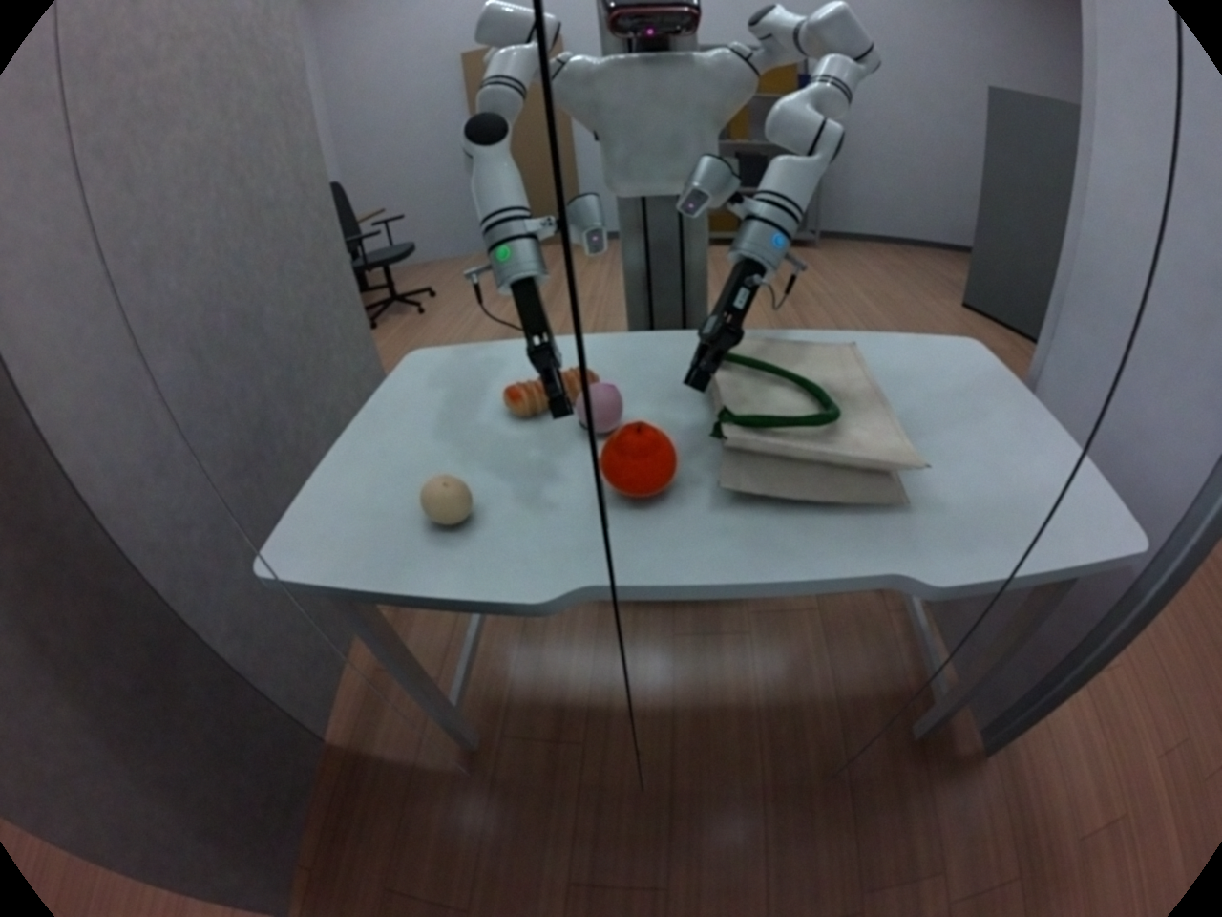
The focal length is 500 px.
Please work out how wide the red orange round fruit at pixel (643, 454) is. (Unit: cm) About 8.3 centimeters
Which one is more distant from the lens: the beige round food at pixel (456, 496) or the beige handbag at pixel (804, 393)? The beige handbag
Distance of the beige handbag at pixel (804, 393) relative to the beige round food at pixel (456, 496), in cm? About 44.5 centimeters
